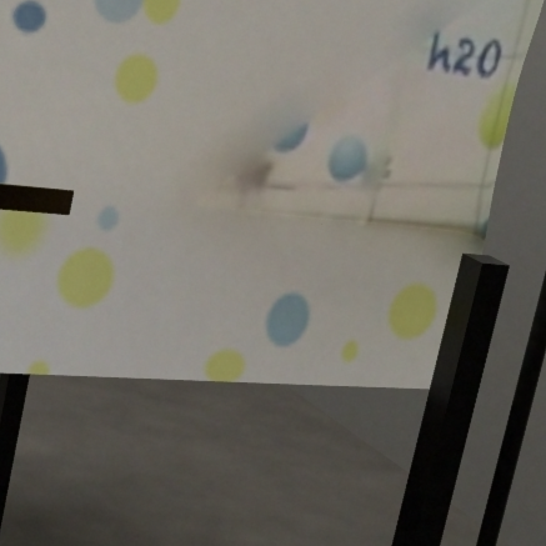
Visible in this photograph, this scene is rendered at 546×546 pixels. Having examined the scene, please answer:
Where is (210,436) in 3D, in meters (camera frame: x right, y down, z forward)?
(-0.112, 0.294, 3.231)

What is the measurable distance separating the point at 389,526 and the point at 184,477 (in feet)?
1.146

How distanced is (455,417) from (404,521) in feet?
0.362

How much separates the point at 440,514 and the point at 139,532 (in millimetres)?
1179

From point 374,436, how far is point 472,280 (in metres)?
1.846

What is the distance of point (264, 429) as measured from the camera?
3340mm

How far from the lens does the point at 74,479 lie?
287.7 centimetres

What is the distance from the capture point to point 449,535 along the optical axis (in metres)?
2.998

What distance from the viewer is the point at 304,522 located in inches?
114.51

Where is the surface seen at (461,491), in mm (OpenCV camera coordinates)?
(329, 381, 3136)

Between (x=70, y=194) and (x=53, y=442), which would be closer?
(x=70, y=194)

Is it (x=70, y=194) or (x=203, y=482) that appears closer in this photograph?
(x=70, y=194)

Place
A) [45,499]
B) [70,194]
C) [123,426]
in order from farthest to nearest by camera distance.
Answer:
[123,426]
[45,499]
[70,194]

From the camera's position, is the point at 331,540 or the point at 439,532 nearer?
the point at 439,532

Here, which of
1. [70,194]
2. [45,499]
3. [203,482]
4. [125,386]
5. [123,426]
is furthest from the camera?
[125,386]

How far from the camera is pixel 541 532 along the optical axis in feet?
9.673

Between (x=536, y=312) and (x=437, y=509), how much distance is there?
0.195 metres

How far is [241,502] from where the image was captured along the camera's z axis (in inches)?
115.60

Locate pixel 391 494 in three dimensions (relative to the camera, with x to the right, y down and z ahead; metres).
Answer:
(0.207, 0.386, 3.138)

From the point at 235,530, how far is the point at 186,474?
0.229m

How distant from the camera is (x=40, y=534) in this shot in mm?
2629

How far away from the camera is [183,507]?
2.857m

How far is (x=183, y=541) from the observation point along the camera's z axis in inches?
107.08
